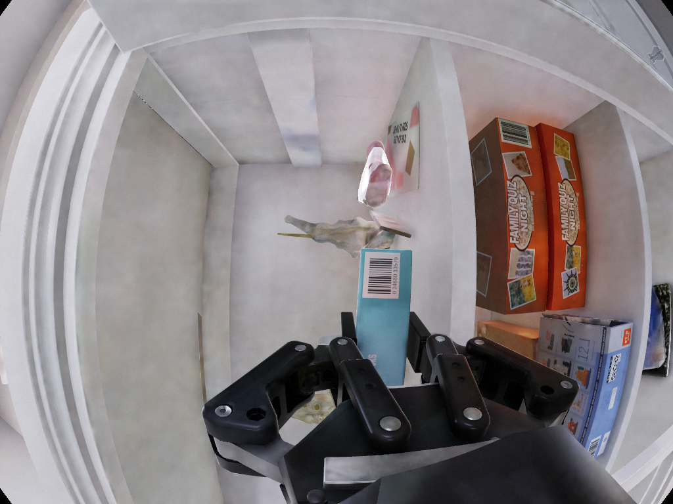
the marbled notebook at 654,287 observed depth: 12.0 inches
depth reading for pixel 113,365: 10.7 inches
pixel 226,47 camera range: 9.4 inches
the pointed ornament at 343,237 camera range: 15.8 inches
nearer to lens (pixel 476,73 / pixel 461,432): pixel 461,432
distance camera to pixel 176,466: 14.5 inches
